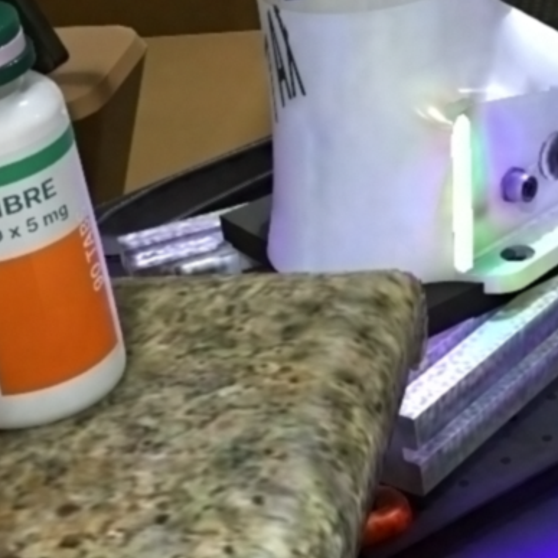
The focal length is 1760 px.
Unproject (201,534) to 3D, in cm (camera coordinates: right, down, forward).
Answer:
(-1.9, 6.1, 42.0)

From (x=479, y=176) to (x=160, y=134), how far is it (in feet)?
3.709

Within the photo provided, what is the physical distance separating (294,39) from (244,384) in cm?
36.8

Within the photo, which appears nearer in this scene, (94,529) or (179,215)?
(94,529)

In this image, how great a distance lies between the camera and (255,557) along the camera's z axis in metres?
0.409

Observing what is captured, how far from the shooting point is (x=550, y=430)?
819 mm

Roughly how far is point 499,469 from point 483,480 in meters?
0.011

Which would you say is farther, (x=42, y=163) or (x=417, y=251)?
(x=417, y=251)

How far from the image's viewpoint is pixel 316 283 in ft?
1.724

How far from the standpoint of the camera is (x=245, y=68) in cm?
208.0

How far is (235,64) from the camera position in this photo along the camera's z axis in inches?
82.59

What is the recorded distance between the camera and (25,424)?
0.472 m

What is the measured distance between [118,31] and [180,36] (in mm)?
628

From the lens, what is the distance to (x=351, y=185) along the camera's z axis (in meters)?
0.836

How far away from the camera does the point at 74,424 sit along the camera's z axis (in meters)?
0.474

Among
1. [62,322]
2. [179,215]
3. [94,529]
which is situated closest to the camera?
[94,529]

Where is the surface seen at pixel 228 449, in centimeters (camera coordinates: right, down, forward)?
(-1.3, 4.4, 45.1)
